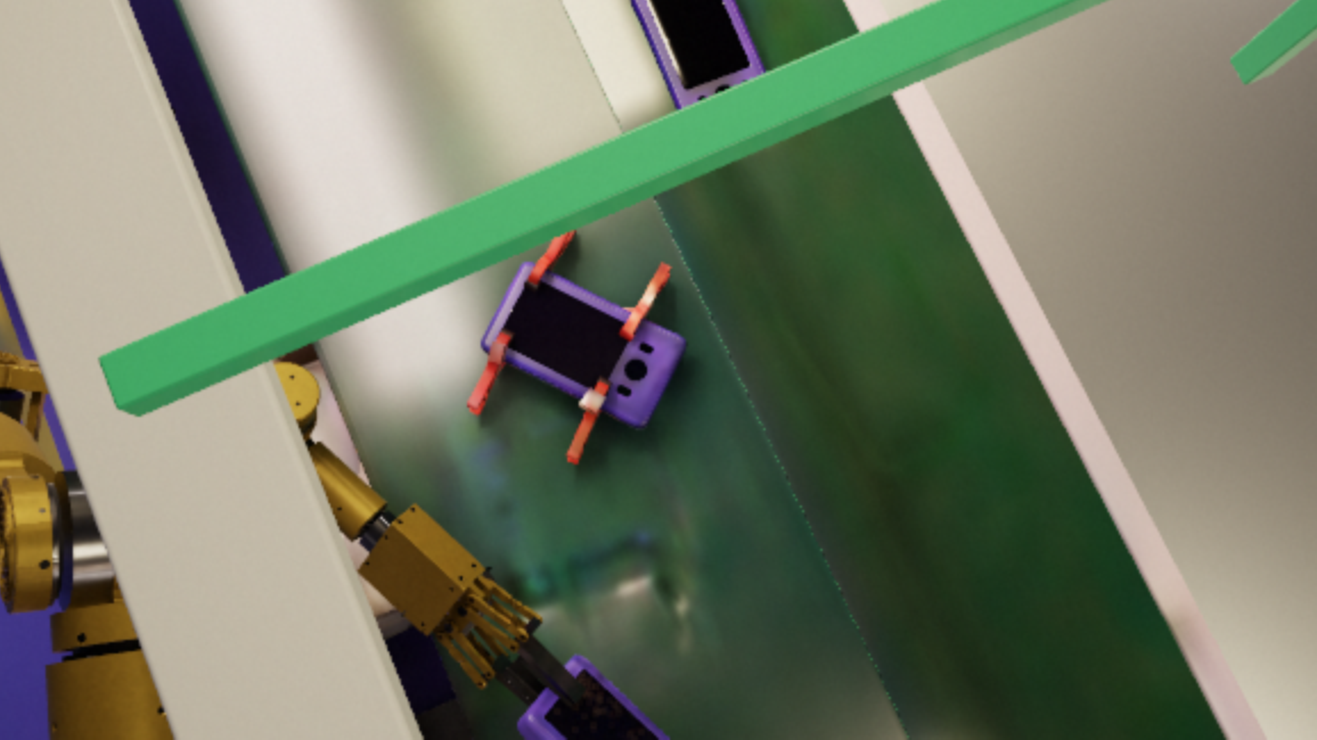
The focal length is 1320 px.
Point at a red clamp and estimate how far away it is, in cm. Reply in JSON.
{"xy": [500, 349], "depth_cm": 139.3}
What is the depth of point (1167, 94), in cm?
96.5
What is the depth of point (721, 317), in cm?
145.7
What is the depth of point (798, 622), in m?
1.39
